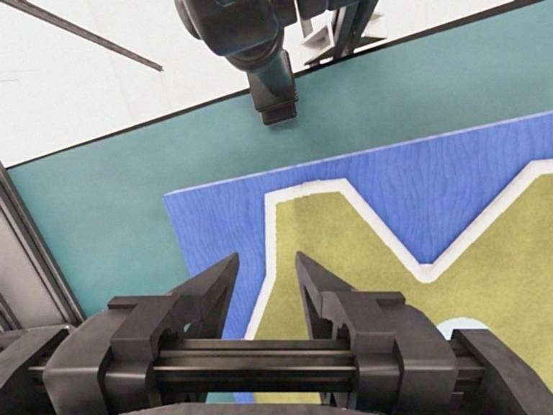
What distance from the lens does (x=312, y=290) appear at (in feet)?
0.363

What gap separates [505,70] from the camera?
0.186 m

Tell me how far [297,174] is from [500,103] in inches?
7.43

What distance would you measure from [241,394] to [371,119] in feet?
1.025

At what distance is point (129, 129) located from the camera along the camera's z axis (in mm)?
259

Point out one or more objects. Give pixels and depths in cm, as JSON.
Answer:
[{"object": "board", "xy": [217, 225], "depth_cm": 19.0}]

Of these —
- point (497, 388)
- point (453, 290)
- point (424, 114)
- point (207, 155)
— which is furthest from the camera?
point (207, 155)

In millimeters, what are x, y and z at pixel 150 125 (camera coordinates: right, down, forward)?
(-138, -89, 248)

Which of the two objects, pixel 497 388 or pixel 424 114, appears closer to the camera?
pixel 497 388

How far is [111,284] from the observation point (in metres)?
0.324

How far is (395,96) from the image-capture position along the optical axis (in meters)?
0.202

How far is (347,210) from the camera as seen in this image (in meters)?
0.164

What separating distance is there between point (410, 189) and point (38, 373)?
19.6 cm

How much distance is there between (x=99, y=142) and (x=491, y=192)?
371 millimetres

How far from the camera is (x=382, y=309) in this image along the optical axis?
74 millimetres

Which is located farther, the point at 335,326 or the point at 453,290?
the point at 453,290

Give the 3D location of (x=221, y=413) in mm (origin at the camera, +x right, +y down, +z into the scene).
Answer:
(-10, 37, 41)

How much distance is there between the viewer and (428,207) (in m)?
0.159
